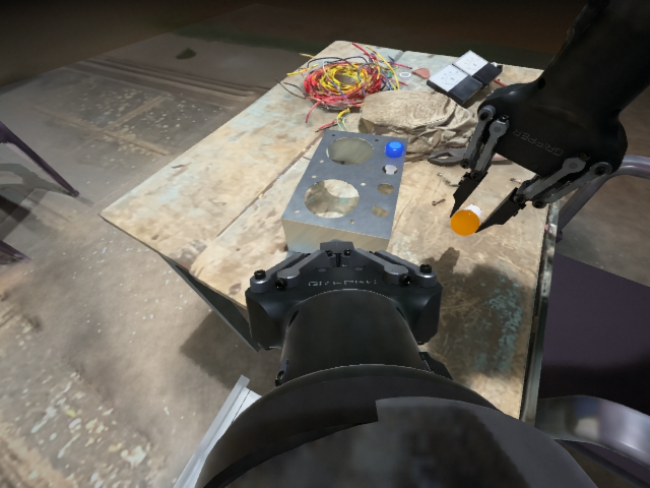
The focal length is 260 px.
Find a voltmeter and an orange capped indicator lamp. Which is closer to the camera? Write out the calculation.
Voltmeter: pixel (449, 78), depth ≈ 55.6 cm
Orange capped indicator lamp: pixel (469, 220), depth ≈ 26.9 cm
Depths: 26.9 < 55.6
Closer: orange capped indicator lamp
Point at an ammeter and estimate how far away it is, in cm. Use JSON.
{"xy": [469, 65], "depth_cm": 58.2}
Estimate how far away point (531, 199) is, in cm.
21.5
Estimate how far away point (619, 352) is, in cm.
54.2
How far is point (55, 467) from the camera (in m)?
0.820
